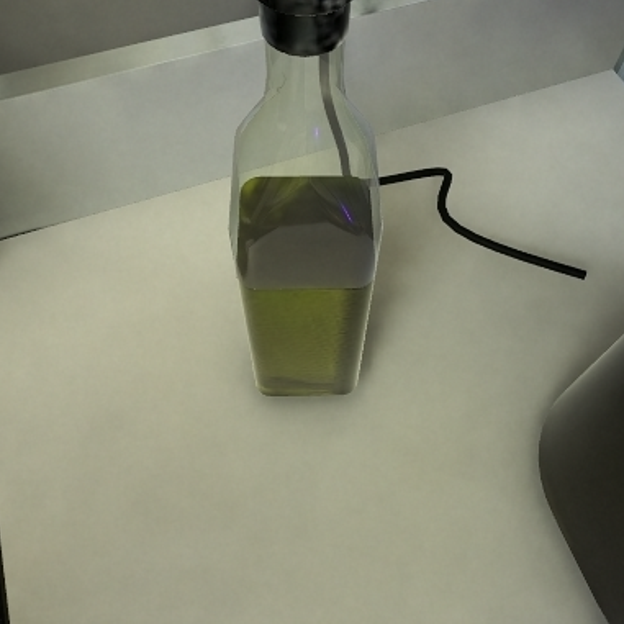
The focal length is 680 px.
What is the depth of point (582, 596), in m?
0.330
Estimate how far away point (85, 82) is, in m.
0.357
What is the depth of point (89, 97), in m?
0.365
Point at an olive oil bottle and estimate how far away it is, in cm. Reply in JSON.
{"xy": [289, 174], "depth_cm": 22.5}
